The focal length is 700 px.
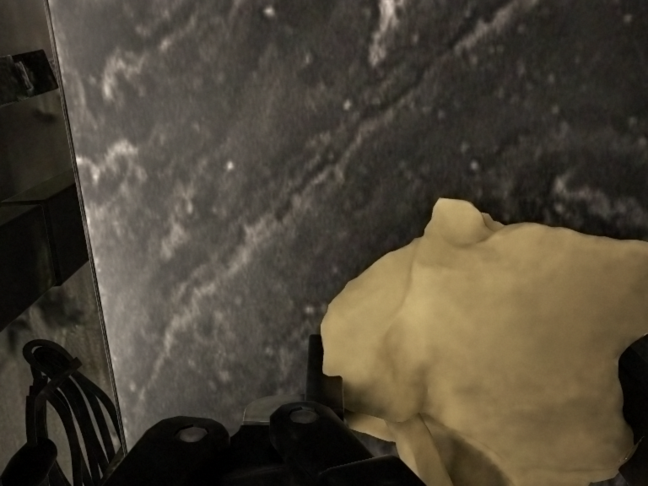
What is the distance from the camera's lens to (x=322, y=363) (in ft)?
0.482

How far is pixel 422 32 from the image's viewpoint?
0.528ft

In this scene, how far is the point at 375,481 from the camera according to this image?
0.095 m

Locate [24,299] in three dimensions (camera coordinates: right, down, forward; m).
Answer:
(-0.242, 0.046, 0.564)

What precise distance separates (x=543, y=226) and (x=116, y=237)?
4.04 inches

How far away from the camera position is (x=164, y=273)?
178 millimetres

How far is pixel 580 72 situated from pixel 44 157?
1.003 meters

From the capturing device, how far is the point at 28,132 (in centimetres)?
103.0

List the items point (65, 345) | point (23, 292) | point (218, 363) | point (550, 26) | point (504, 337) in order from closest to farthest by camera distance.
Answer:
point (504, 337) < point (550, 26) < point (218, 363) < point (23, 292) < point (65, 345)

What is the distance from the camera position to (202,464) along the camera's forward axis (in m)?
0.107

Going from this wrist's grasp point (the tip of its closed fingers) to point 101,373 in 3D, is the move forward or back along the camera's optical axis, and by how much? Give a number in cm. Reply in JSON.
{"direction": "forward", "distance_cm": 96.8}

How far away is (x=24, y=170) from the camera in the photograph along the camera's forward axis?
1.046 meters

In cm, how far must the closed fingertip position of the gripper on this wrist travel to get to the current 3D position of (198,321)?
6.7

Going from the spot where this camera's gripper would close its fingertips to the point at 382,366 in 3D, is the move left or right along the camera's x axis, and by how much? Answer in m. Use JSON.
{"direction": "left", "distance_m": 0.021}

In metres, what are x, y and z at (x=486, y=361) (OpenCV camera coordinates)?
(0.032, 0.024, 0.139)

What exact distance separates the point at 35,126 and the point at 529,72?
994 mm

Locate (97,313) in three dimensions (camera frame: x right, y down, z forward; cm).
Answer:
(-36.0, 11.2, 110.9)

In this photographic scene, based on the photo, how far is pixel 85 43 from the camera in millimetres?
163

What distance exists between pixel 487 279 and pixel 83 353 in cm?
108.7

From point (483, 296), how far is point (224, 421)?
8.6cm

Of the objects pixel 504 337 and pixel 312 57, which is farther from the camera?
pixel 312 57

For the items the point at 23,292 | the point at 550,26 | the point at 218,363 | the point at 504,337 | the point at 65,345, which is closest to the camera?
the point at 504,337

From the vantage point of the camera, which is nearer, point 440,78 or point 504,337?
point 504,337

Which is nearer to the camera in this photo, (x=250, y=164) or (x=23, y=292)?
(x=250, y=164)

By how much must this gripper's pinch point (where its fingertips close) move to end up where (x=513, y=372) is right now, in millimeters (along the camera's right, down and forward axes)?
(4, -5, -34)

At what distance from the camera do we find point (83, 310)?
43.63 inches

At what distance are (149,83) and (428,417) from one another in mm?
101
